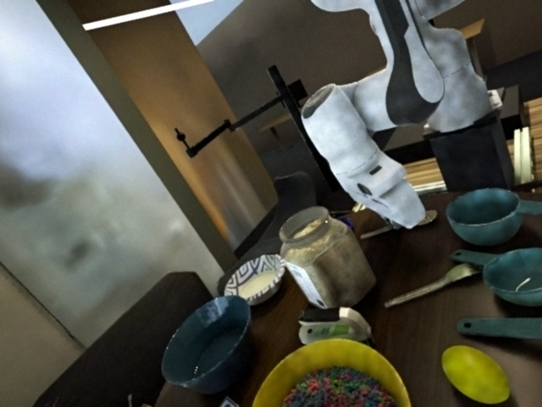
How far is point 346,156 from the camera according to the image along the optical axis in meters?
0.515

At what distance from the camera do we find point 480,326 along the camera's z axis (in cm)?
36.4

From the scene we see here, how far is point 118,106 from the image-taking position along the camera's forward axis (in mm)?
1851

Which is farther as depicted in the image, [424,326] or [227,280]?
[227,280]

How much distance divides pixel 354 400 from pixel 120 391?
58.80 inches

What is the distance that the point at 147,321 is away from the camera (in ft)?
5.119

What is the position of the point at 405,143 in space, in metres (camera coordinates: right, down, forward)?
(0.582, -0.260, 1.355)

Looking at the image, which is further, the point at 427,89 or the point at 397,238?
the point at 397,238

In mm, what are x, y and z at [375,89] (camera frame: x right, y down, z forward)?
(165, -181, 492)

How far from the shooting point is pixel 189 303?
1731 mm

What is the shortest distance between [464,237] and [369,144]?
202 mm

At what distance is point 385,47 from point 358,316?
395mm

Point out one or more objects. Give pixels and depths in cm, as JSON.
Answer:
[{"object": "yellow lemon", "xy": [478, 374], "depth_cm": 29.8}, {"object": "yellow bowl", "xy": [284, 381], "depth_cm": 38.3}, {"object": "dark blue large bowl", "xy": [223, 330], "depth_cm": 59.3}, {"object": "large teal measuring cup", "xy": [468, 219], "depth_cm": 51.8}]

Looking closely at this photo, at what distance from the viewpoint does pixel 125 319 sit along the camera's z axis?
1638mm

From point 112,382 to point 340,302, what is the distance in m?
1.414

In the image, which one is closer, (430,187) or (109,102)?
(430,187)

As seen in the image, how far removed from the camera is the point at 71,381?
1389mm

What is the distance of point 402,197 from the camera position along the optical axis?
0.490m
